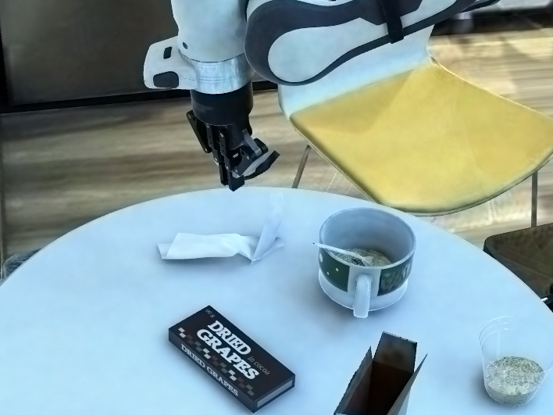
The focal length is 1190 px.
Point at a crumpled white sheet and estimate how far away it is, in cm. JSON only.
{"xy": [225, 241], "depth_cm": 156.3}
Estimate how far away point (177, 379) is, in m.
1.39
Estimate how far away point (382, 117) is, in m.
2.42
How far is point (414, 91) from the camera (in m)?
2.48
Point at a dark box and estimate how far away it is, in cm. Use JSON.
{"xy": [263, 379], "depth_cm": 136.9}
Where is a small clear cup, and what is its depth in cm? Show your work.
Pixel: (539, 337)
Endpoints: (486, 389), (538, 321)
Size in the image = sqrt((538 - 486)**2 + (389 - 321)**2) = 86 px
Real size ~ 10.0 cm
Depth = focal length * real size / size in the image = 1190 * 10.0 / 86 = 138.4 cm
